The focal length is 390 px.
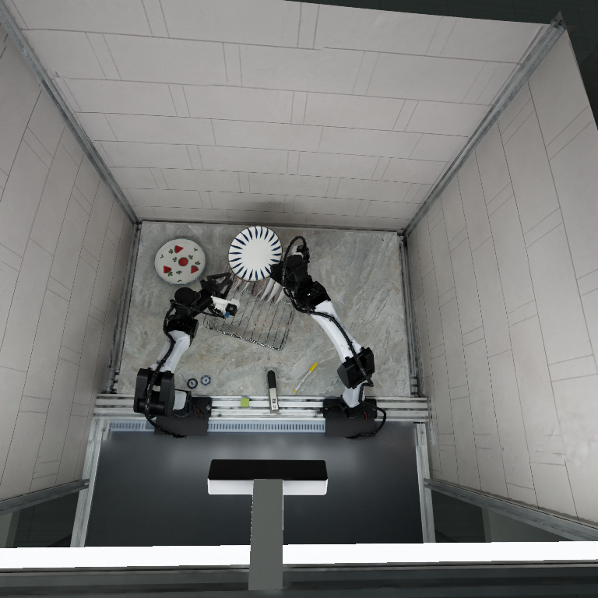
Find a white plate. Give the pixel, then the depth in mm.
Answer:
[247, 258], 1379 mm

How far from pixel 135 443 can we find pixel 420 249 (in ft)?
4.354

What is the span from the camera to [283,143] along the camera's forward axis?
4.118 feet

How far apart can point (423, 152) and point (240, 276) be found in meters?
0.738

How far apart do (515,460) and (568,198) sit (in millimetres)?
645

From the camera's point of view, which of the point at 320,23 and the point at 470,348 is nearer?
the point at 320,23

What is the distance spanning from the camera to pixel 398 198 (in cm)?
153.7

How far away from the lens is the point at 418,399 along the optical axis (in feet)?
4.966

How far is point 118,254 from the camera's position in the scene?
1.573 m

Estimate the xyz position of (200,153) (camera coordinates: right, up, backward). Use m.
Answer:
(-0.327, 0.485, -1.301)

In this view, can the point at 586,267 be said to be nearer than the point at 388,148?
Yes

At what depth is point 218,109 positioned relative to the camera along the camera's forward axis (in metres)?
1.120

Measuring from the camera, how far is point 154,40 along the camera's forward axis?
0.917m

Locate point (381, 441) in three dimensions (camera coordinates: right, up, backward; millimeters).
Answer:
(305, -530, -1454)

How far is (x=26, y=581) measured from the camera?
0.449 m

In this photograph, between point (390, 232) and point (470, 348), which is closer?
point (470, 348)

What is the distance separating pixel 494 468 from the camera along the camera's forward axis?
3.572ft

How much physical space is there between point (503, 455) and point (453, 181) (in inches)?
34.80
